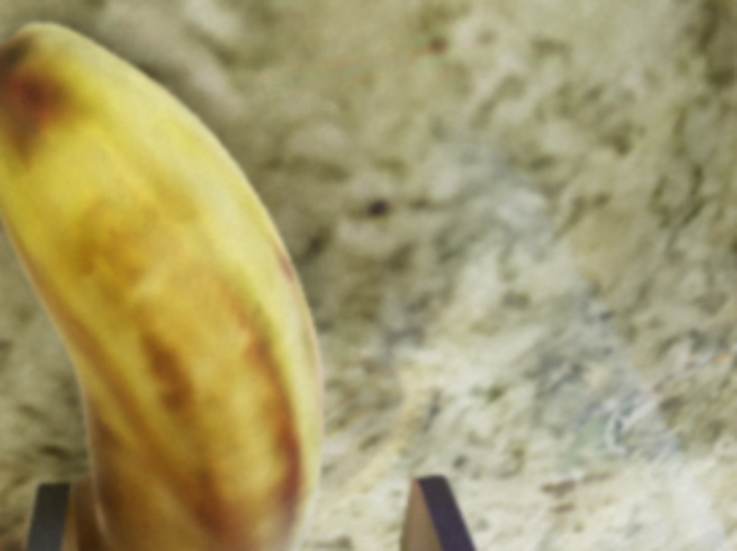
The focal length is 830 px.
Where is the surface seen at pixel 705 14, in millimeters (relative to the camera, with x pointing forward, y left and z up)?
(132, -60, 42)

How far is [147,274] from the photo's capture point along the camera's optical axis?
0.326 ft

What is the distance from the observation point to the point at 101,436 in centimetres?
12.4

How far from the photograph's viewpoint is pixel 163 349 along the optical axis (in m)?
0.10

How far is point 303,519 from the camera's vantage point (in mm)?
141

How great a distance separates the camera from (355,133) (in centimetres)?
13.0

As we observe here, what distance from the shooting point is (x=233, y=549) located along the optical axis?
0.429 feet

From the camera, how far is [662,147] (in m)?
0.15

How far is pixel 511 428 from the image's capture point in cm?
18.9

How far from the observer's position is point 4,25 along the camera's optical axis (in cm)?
10.5
